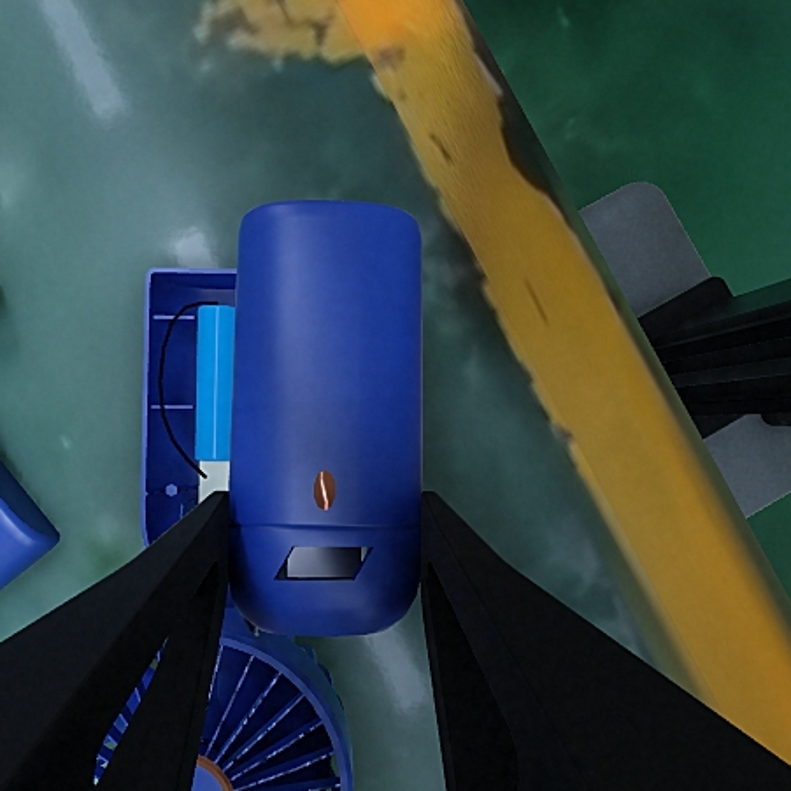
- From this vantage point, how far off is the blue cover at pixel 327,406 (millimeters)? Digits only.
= 109
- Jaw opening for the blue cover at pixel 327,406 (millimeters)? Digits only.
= 40
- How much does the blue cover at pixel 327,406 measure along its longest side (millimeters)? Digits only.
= 89
